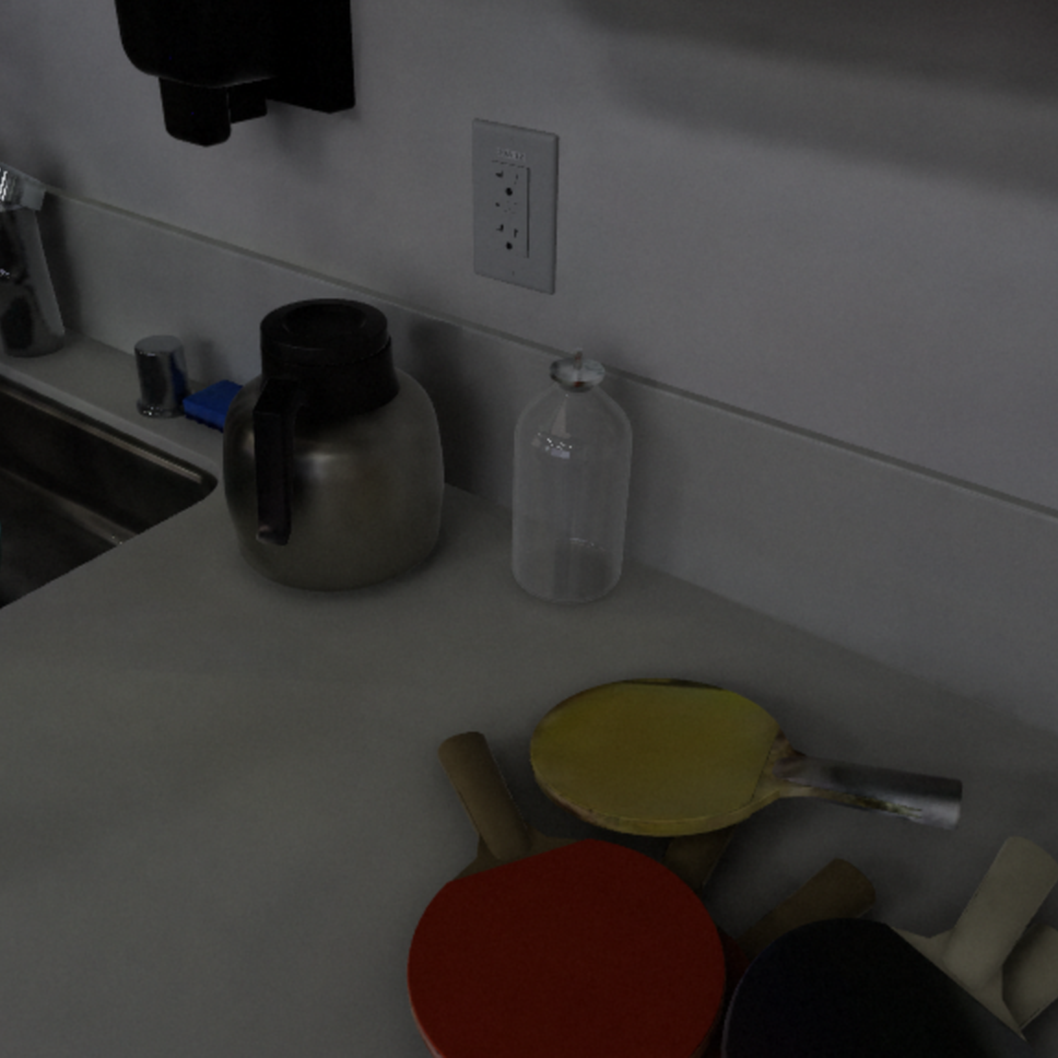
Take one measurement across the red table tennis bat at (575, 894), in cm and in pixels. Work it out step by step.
True size: about 13.1 cm
Endpoints: (434, 894), (696, 894)
Size in the image = 696 - 434 = 262 px
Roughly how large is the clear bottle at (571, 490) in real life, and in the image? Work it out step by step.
True size: about 18.9 cm
Endpoints: (568, 604), (576, 348)
Size in the image = sqrt((576 - 568)^2 + (604 - 348)^2) = 256 px
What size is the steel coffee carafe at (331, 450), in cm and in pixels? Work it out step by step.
True size: about 16.9 cm
Endpoints: (325, 364), (341, 591)
Size in the image = sqrt((341 - 325)^2 + (591 - 364)^2) = 228 px
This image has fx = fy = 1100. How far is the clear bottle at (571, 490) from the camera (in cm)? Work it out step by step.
Depth = focal length * true size / size in the image = 1100 * 18.9 / 256 = 81.2 cm
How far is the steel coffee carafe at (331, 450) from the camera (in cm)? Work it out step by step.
Depth = focal length * true size / size in the image = 1100 * 16.9 / 228 = 81.5 cm
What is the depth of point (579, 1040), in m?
0.475
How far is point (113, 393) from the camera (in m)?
1.060
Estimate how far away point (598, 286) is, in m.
0.790
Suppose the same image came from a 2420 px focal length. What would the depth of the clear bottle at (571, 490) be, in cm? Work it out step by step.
Depth = focal length * true size / size in the image = 2420 * 18.9 / 256 = 178.7 cm
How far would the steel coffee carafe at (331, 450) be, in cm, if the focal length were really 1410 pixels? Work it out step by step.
Depth = focal length * true size / size in the image = 1410 * 16.9 / 228 = 104.5 cm
